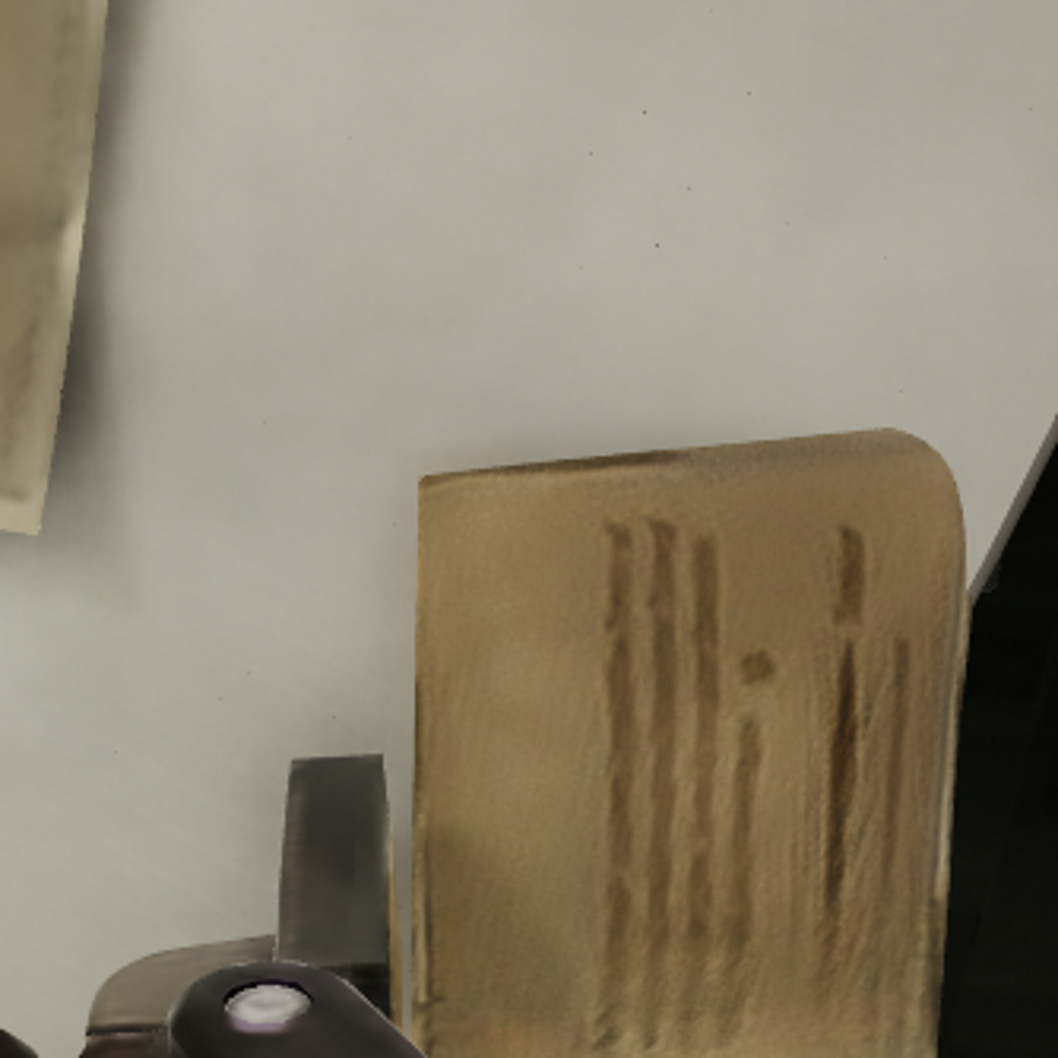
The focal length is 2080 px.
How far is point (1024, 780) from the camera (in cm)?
97.2
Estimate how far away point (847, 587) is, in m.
0.172
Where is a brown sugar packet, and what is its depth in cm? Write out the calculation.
Location: (707, 638)
Endpoints: (411, 783), (953, 783)
Span in the image = 953 − 411 = 542 px
Real span ≈ 4.7 cm
Depth = focal length × real span / span in the image = 2080 × 4.7 / 542 = 18.0 cm
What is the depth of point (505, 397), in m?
0.169
